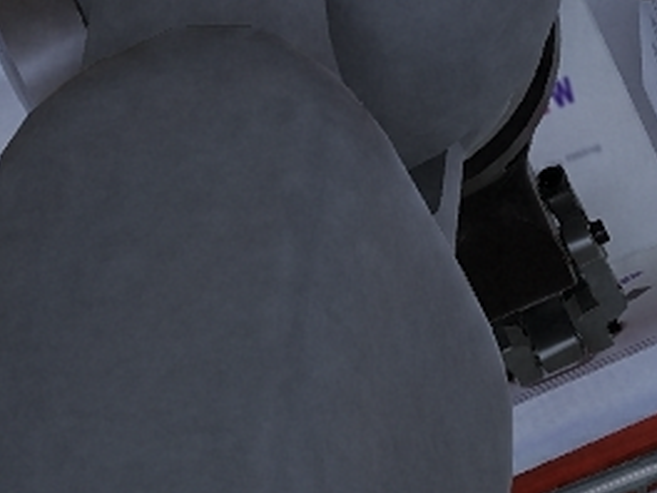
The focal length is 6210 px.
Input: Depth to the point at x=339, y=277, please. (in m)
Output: 1.03 meters
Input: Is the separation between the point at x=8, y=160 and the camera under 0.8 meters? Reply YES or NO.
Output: NO
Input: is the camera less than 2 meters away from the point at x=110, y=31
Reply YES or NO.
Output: YES
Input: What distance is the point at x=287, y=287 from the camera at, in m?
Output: 1.02 meters
